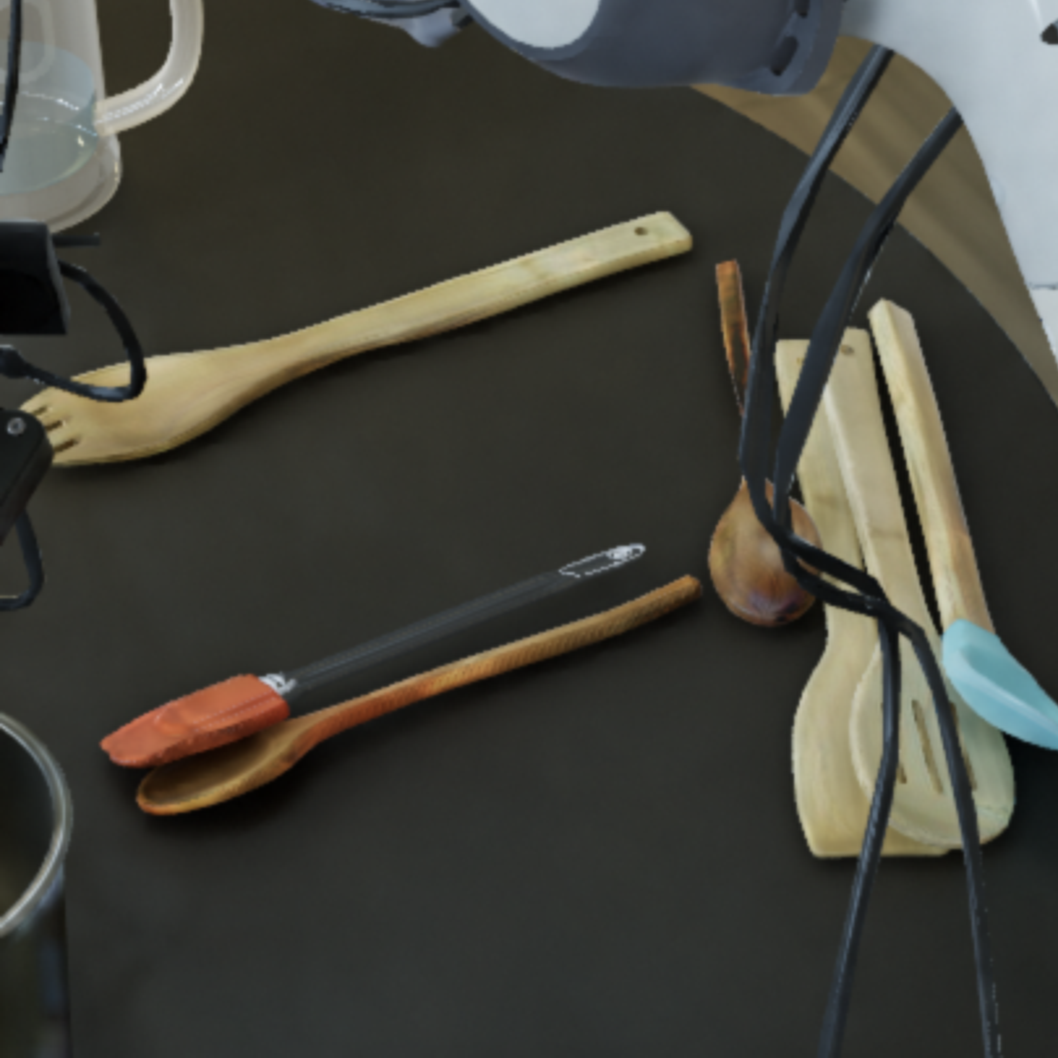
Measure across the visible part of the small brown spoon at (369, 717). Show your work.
Actual size ≈ 22.4 cm
Endpoints: (138, 802), (694, 600)
Size in pixels = √((694 − 138)² + (802 − 600)²) = 592 px
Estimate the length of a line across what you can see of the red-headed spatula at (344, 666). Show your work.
Actual size ≈ 21.9 cm
Endpoints: (109, 755), (642, 556)
Size in pixels = √((642 − 109)² + (755 − 556)²) = 569 px
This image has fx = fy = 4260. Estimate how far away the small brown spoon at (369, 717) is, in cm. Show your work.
Distance from the camera = focal length × actual size ÷ size in pixels = 4260 × 22.4 ÷ 592 = 161.2 cm
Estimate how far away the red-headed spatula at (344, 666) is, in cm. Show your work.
Distance from the camera = focal length × actual size ÷ size in pixels = 4260 × 21.9 ÷ 569 = 164.0 cm
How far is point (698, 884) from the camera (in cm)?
149.4
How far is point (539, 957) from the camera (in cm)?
146.2
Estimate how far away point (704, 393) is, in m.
1.720
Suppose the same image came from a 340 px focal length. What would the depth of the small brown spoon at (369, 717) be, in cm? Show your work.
Distance from the camera = focal length × actual size ÷ size in pixels = 340 × 22.4 ÷ 592 = 12.9 cm
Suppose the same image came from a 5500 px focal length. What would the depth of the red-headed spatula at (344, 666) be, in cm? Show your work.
Distance from the camera = focal length × actual size ÷ size in pixels = 5500 × 21.9 ÷ 569 = 211.7 cm
